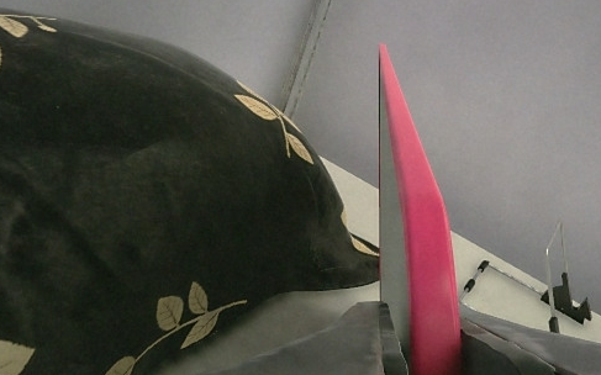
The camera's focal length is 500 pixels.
extra camera distance the metal stand at (551, 296) compared to the spot at (406, 205): 19 inches.
real distance the spot at (161, 191) to the metal stand at (551, 296): 18 inches.
farthest of the spot at (162, 185) and the spot at (571, 191): The spot at (571, 191).
depth reading for the spot at (571, 90): 29 inches.
the spot at (406, 205) / the spot at (195, 49) distance: 28 inches.
